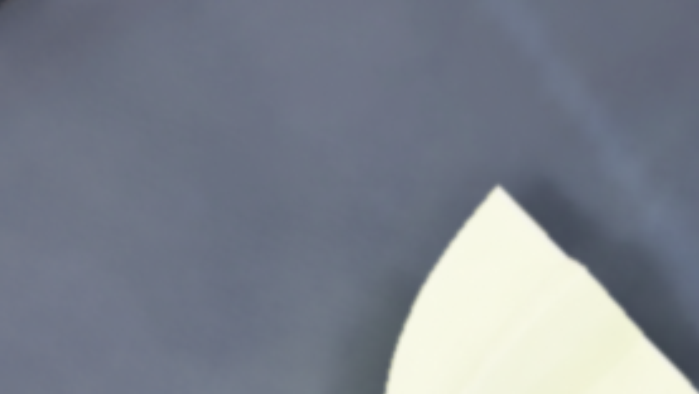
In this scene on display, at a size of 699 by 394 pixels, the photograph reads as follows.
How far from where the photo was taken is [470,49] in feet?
2.210

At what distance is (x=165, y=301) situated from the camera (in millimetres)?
654

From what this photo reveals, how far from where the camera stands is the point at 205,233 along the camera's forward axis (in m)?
0.660

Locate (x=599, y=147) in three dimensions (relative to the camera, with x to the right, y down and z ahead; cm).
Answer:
(4.3, -0.8, 66.4)

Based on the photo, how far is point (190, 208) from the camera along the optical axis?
2.172 ft

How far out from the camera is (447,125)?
667 millimetres

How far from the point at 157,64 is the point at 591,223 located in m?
0.081

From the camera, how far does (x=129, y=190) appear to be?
664 mm

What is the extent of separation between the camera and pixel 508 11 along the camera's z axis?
2.220ft

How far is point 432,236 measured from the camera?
0.657 m

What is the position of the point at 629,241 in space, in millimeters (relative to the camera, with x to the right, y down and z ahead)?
(47, 7, 655)

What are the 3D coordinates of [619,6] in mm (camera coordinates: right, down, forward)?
(47, -33, 676)

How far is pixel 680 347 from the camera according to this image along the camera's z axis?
0.646 meters
